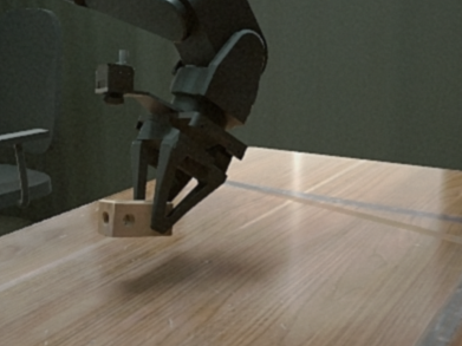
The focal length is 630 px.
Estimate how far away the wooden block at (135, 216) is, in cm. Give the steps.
Physical size ≈ 3.2 cm
Edge pixels: (135, 201), (135, 237)
Apparent size = 237 − 201 = 36 px
Distance from the camera = focal length × physical size / apparent size = 630 × 3.2 / 36 = 56.0 cm
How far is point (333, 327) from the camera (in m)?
0.484
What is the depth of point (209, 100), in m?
0.552
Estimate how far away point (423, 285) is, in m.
0.549
